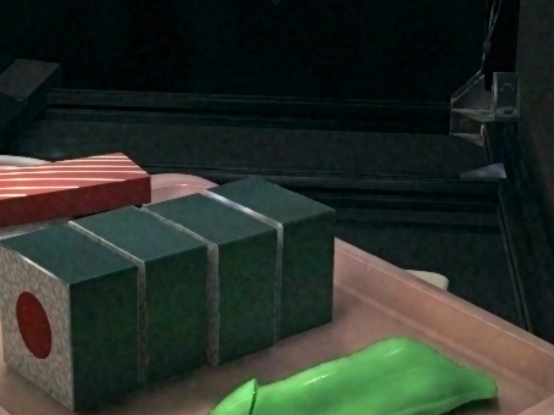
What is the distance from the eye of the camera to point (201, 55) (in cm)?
99.5

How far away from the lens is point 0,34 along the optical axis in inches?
41.18

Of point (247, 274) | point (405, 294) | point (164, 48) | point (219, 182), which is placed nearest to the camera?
point (247, 274)

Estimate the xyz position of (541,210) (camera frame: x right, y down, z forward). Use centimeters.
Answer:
(16.6, 0.2, 83.4)

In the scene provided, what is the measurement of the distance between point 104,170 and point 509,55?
57.4cm

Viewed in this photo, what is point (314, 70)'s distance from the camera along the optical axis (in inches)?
38.98

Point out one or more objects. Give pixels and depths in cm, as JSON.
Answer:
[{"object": "dark green block", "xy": [81, 286], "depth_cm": 33.2}]

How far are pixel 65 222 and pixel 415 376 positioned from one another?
0.428ft

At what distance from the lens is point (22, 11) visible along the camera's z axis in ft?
3.38

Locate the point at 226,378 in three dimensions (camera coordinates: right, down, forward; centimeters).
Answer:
(-1.4, 4.7, 36.4)

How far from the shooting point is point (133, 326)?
1.138ft

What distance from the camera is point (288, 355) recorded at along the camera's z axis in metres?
0.38

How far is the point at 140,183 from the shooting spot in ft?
1.39

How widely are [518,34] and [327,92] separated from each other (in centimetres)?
14.6

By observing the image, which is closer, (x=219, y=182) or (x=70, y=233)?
(x=70, y=233)

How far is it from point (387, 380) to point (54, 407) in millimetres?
88

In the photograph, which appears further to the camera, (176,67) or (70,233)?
(176,67)

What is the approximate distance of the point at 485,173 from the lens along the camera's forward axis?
0.83 m
